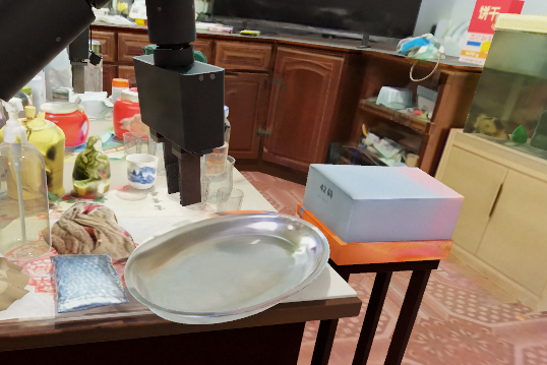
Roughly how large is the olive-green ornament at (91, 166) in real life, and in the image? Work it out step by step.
True size ≈ 11.2 cm
Endpoints: (91, 135), (91, 195)
Size in the image = 195 - 135 = 60 px
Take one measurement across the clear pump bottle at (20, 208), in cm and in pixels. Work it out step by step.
True size ≈ 16.0 cm
Endpoints: (15, 143), (25, 260)
Size in the image = sqrt((25 - 15)^2 + (260 - 143)^2) = 117 px
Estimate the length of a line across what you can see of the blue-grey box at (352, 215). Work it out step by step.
True size ≈ 27.6 cm
Endpoints: (295, 213), (457, 219)
Size in the image = sqrt((457 - 295)^2 + (219 - 213)^2) = 162 px
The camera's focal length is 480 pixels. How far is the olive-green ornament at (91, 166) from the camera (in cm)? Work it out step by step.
Depth = focal length * true size / size in the image = 480 * 11.2 / 60 = 89.6 cm
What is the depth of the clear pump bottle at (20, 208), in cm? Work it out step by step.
Depth = focal length * true size / size in the image = 480 * 16.0 / 117 = 65.6 cm
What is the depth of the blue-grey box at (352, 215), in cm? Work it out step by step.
Depth = focal length * true size / size in the image = 480 * 27.6 / 162 = 81.8 cm
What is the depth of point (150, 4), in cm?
44.8
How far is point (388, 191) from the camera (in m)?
0.790
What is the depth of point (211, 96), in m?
0.443
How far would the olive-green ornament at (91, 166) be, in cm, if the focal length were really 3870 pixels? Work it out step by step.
Depth = focal length * true size / size in the image = 3870 * 11.2 / 60 = 722.4 cm
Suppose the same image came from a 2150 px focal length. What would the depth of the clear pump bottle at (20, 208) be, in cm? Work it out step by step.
Depth = focal length * true size / size in the image = 2150 * 16.0 / 117 = 294.0 cm
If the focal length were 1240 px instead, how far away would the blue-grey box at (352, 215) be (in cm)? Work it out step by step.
Depth = focal length * true size / size in the image = 1240 * 27.6 / 162 = 211.3 cm
